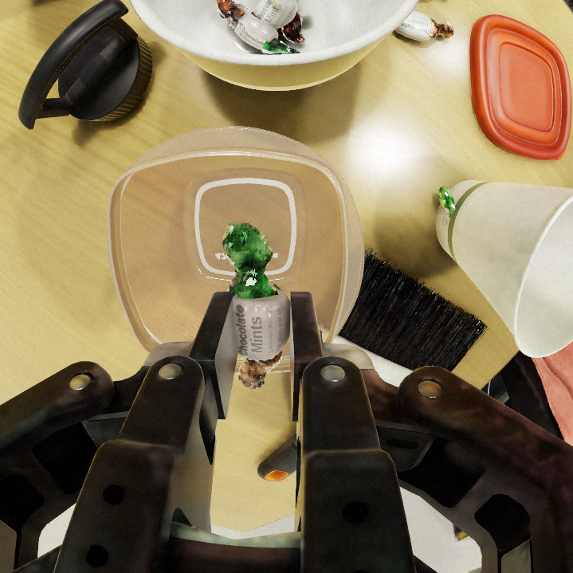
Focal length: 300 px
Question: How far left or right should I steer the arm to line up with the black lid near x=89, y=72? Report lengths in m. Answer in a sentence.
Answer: With respect to the gripper tips, the lateral displacement of the black lid near x=89, y=72 is 0.115 metres to the left.

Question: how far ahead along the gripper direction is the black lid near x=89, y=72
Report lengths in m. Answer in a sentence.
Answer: Looking down the gripper's axis, the fingertips are behind the black lid near x=89, y=72 by 0.084 metres.

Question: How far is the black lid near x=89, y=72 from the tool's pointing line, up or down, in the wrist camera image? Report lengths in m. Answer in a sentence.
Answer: The end-effector-frame vertical offset from the gripper line to the black lid near x=89, y=72 comes out to 0.119 metres up.

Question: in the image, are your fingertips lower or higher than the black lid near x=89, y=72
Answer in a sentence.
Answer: The fingertips are lower in the image.

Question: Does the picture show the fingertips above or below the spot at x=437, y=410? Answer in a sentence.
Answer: In the picture, the fingertips are above the spot at x=437, y=410.

